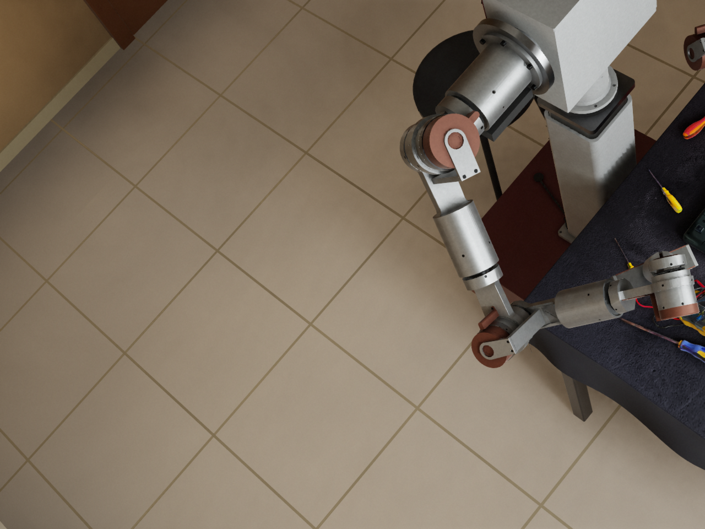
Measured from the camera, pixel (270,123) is 3.58 m away.
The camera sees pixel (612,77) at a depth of 2.14 m.
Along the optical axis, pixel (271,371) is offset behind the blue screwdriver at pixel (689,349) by 1.12 m.
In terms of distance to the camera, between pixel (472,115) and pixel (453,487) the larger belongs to pixel (453,487).
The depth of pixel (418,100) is 2.85 m.
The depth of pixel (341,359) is 3.11 m.
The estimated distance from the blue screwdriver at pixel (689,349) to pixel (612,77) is 0.58 m.
